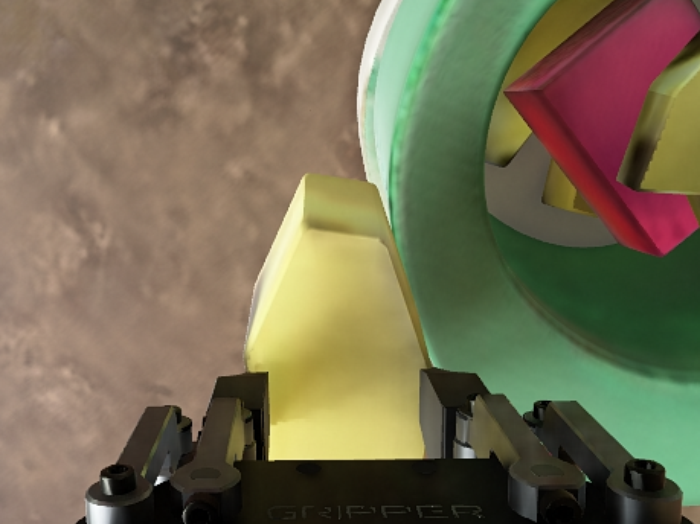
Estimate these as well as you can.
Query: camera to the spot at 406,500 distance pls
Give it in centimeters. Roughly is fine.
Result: The estimated depth of the spot at 406,500 from the camera is 13 centimeters.
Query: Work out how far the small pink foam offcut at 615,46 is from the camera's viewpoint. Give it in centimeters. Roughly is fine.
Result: The small pink foam offcut at 615,46 sits 32 centimeters from the camera.
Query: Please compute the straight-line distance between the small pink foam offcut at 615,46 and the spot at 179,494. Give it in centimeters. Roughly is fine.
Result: The segment joining the small pink foam offcut at 615,46 and the spot at 179,494 has a length of 27 centimeters.
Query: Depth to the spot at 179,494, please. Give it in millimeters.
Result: The estimated depth of the spot at 179,494 from the camera is 116 millimeters.
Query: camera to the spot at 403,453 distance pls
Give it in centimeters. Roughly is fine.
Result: The distance between the lens and the spot at 403,453 is 22 centimeters.
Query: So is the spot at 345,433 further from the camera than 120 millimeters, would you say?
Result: yes
